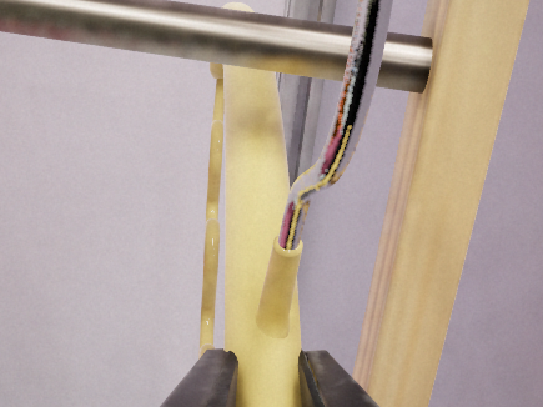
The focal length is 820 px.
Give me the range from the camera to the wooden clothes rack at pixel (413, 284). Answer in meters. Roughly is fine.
About 0.15 meters

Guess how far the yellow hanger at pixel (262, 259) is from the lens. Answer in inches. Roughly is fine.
About 5 inches

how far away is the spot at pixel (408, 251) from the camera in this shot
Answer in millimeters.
About 146 millimeters

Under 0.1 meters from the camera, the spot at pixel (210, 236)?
No

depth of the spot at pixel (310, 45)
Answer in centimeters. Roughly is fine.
About 14 centimeters

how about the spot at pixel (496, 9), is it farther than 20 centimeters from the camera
No

